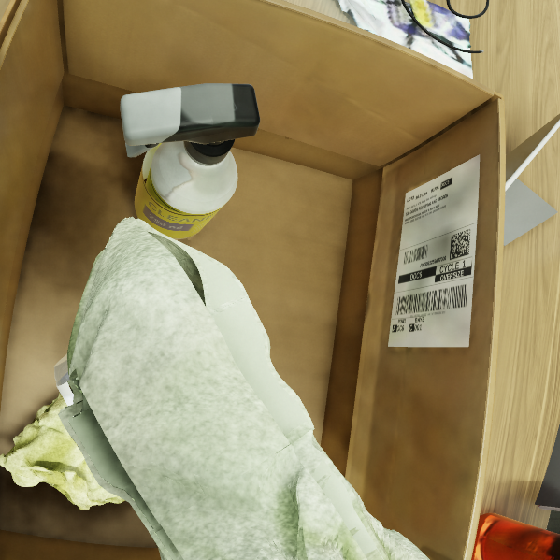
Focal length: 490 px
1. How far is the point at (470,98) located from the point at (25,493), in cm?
approximately 56 centimetres
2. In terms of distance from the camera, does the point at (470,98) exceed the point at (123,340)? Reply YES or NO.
YES
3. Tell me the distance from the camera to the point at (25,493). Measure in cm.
approximately 42 centimetres
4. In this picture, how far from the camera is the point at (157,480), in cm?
approximately 15 centimetres
